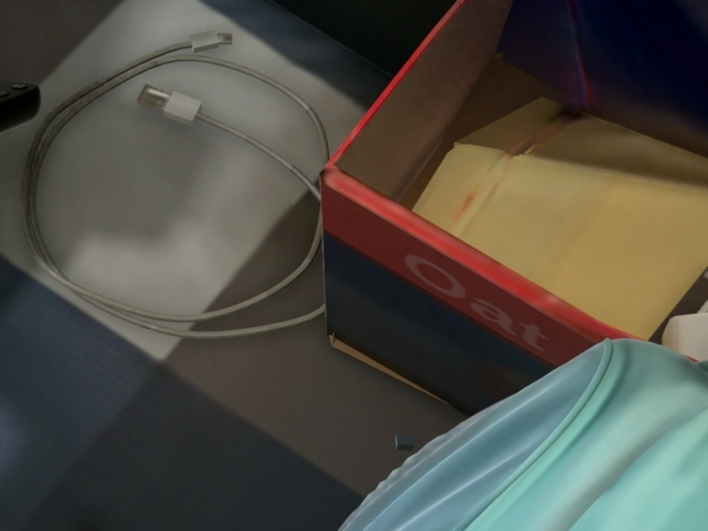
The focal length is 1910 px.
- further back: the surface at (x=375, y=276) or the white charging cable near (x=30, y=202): the white charging cable near (x=30, y=202)
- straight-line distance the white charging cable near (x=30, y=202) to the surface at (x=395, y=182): 22.8 cm
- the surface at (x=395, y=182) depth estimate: 99.1 cm
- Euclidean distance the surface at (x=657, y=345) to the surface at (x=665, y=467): 8.7 cm
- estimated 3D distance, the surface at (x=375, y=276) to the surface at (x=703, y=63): 19.7 cm
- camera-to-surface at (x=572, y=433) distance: 62.1 cm
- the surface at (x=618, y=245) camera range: 97.9 cm
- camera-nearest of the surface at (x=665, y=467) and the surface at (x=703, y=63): the surface at (x=665, y=467)
